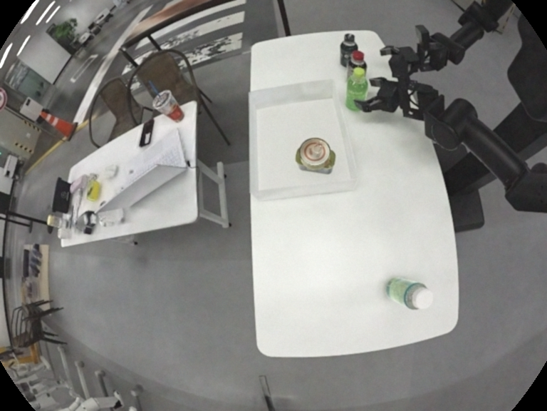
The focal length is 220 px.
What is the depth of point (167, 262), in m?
1.491
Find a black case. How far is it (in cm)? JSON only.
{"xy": [60, 186], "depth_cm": 94.5}
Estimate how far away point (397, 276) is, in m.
0.475
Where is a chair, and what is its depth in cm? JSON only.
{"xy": [157, 67], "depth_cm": 119.6}
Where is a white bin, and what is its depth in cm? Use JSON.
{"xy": [307, 113], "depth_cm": 64.0}
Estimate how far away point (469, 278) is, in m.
0.993
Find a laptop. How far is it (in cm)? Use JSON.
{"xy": [156, 168], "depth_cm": 60.7}
